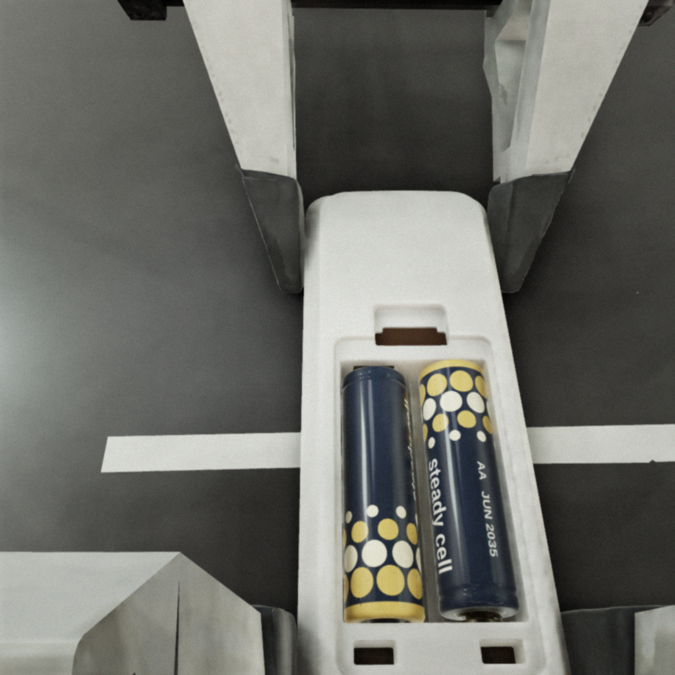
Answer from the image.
more remote of the white strip at 255,445 and the battery at 373,579 = white strip
pixel 294,474 or pixel 297,79 farther away = pixel 297,79
distance from camera to pixel 641,10 (millimeters) = 137
the battery at 373,579–pixel 641,10 distance (millimeters) = 129
pixel 480,281 to the white strip at 255,445 straight line (millimeters) = 64
pixel 297,79 distance from pixel 351,67 (millimeters) = 19
pixel 351,67 distance from viewpoint (millimeters) = 221
